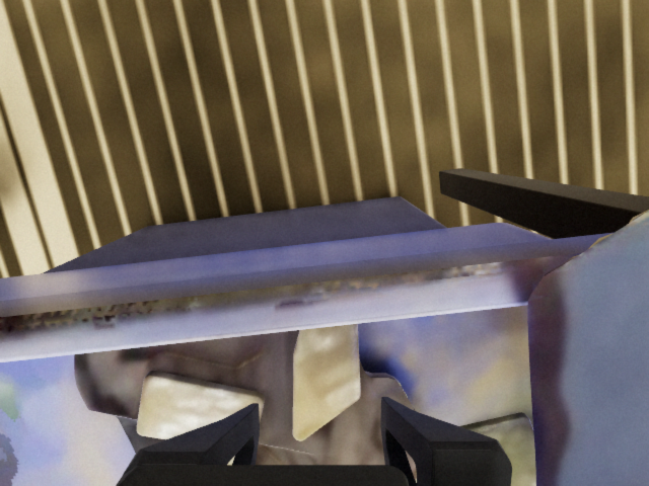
The horizontal and vertical correction to target the spot at pixel (89, 435) is 13 centimetres to the left and 5 centimetres down.
From the end effector fingertips to the spot at pixel (390, 215) it is 29 centimetres.
The sideways and vertical offset from the gripper's axis to the spot at pixel (363, 240) is 2 centimetres to the right and 6 centimetres up.
Along the gripper's pointing direction, the spot at pixel (89, 435) lies ahead of the fingertips by 6 centimetres.
The forward offset of the spot at pixel (363, 240) from the gripper's fingertips along the tool axis is 5 centimetres.
